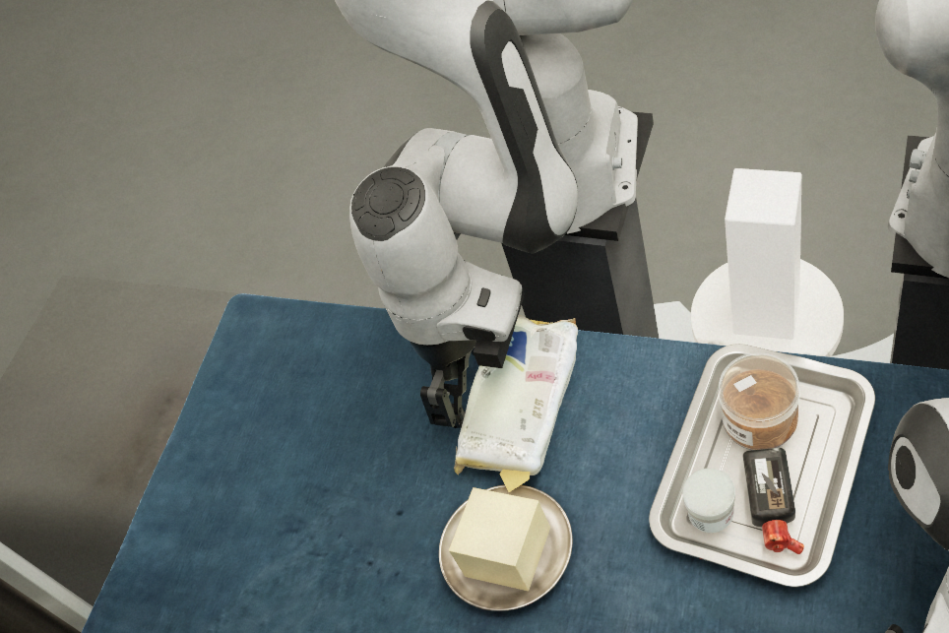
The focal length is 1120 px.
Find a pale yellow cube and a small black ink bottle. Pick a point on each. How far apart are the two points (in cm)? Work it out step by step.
Pale yellow cube: at (481, 538), depth: about 109.9 cm
Small black ink bottle: at (772, 498), depth: about 112.6 cm
Difference across the image: about 28.9 cm
Depth difference = 112.6 - 109.9 = 2.7 cm
Straight-line distance = sqrt(difference across the image^2 + depth difference^2) = sqrt(28.9^2 + 2.7^2) = 29.0 cm
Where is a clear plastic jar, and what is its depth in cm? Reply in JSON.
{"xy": [740, 432], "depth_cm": 117.1}
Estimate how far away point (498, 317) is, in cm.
108.8
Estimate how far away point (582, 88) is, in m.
1.267
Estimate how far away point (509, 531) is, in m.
1.099
